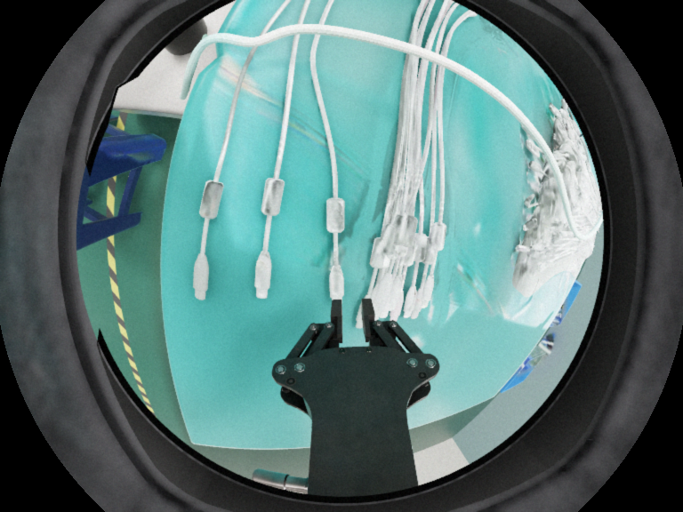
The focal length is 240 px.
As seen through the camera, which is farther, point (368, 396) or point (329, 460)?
point (368, 396)

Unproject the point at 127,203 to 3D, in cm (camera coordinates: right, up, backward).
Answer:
(-76.0, 18.8, -59.9)

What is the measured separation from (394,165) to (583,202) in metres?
0.527

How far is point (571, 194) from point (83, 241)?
120.9 centimetres

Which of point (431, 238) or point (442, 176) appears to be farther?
point (431, 238)

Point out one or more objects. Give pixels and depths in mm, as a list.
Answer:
- white flexible cord (450,67): 130 mm

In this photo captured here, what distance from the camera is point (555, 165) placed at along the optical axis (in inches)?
6.54

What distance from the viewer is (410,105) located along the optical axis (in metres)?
0.194

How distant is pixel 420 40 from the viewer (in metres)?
0.161

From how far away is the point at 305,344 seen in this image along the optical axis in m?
0.138

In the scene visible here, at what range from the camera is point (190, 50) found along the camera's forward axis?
15.09 inches

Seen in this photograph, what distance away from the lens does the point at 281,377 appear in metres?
0.110

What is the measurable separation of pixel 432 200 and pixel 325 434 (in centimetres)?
25.3

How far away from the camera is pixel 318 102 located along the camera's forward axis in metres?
0.183

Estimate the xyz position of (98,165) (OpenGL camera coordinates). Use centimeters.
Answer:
(-62.5, 23.2, -35.6)

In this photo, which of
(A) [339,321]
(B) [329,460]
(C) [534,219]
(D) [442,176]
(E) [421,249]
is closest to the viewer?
(B) [329,460]

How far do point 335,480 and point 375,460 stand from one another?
1.8 cm

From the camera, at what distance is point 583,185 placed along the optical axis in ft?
1.032
